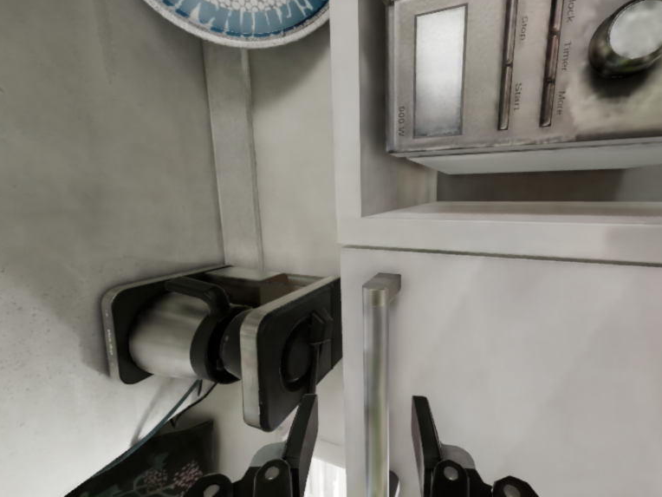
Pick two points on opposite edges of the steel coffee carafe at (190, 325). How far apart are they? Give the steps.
Real size: about 16.3 cm
Edge pixels: (181, 377), (198, 280)
Apparent size = sqrt((198 - 181)^2 + (377 - 280)^2) = 98 px
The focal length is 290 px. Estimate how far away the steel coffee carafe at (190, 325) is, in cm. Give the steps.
Distance = focal length * real size / apparent size = 290 * 16.3 / 98 = 48.2 cm
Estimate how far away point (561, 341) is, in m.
0.162
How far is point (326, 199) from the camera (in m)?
0.615
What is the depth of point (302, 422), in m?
0.123
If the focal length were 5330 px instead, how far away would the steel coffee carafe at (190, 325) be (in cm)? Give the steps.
Distance = focal length * real size / apparent size = 5330 * 16.3 / 98 = 886.5 cm
